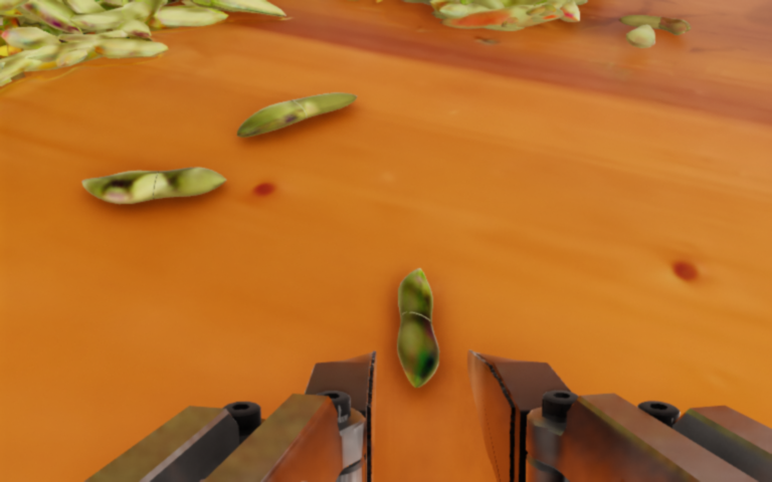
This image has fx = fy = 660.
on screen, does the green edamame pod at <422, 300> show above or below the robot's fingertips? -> The green edamame pod at <422, 300> appears above the robot's fingertips in the photo.
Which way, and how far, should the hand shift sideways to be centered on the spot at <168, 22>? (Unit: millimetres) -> Looks like 119 millimetres left.
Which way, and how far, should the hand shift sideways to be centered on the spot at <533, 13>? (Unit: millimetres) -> Looks like 63 millimetres right.
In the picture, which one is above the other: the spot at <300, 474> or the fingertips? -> The fingertips appear above the spot at <300, 474> in the picture.
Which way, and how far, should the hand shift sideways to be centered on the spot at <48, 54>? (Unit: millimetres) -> Looks like 159 millimetres left.
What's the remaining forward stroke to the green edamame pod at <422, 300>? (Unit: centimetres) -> Estimated 2 centimetres.
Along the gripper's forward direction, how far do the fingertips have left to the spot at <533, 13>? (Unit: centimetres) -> About 17 centimetres along the axis.
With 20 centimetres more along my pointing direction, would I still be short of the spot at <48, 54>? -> no
